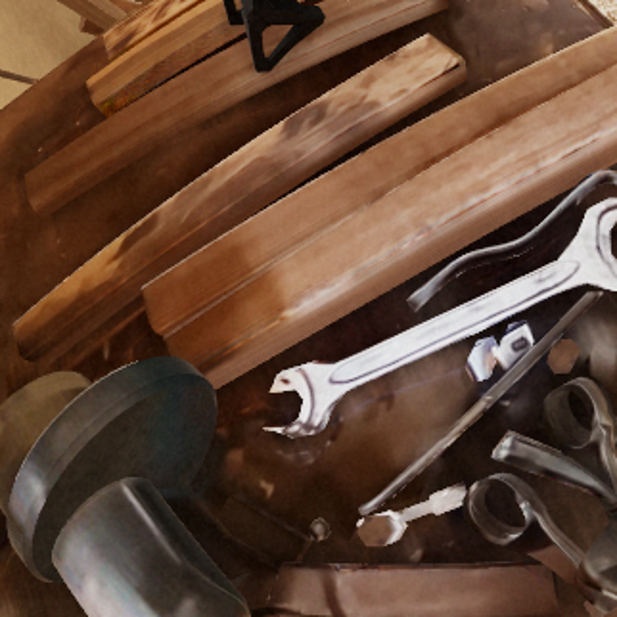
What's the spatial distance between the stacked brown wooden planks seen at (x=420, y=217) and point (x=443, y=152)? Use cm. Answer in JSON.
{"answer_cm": 5.9}
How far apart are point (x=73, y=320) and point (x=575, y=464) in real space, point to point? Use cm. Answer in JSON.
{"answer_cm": 40.6}
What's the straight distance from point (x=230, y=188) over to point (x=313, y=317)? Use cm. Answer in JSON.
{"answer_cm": 13.2}
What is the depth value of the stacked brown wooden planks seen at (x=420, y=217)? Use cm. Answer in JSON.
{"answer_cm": 38.5}
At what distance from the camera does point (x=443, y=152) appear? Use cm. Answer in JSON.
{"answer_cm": 40.4}
